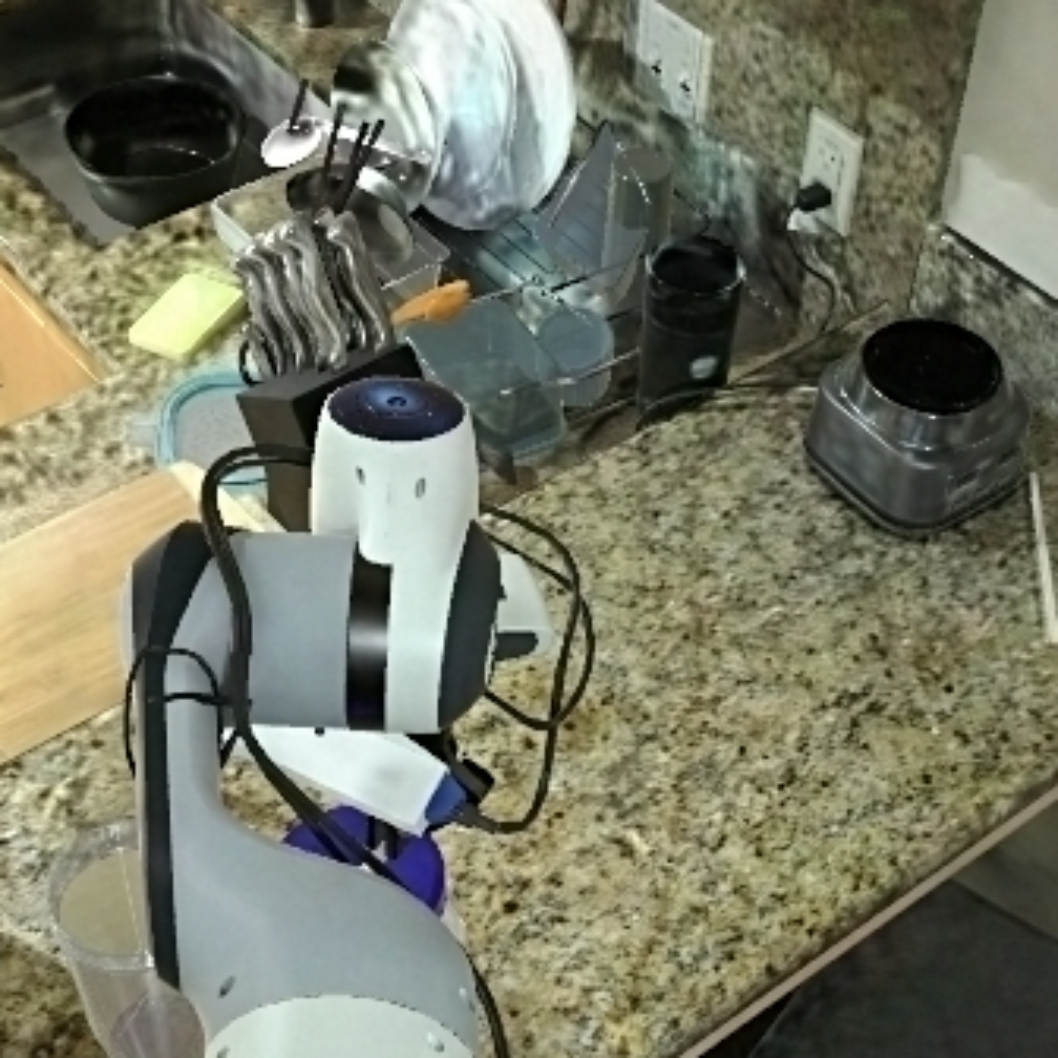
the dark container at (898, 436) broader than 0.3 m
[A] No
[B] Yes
A
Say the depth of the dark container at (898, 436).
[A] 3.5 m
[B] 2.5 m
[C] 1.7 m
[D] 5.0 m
C
